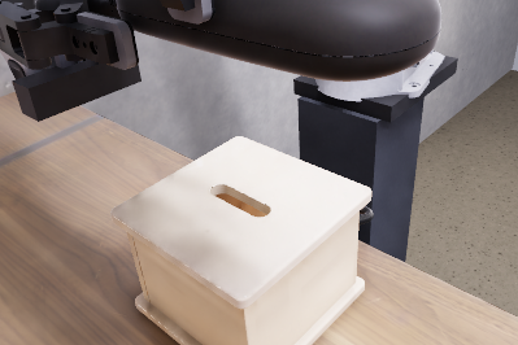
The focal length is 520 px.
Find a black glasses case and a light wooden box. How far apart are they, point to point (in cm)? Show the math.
Black glasses case: at (316, 3), depth ≈ 18.0 cm
Light wooden box: at (281, 274), depth ≈ 34.3 cm
Difference in the image plane ≈ 12.7 cm
Depth difference = 34.3 - 18.0 = 16.3 cm
Straight-line distance = √(difference in the image plane² + depth difference²) = √(12.7² + 16.3²) = 20.7 cm
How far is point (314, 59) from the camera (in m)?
0.181
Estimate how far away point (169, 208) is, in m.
0.407
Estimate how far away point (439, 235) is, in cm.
178.6
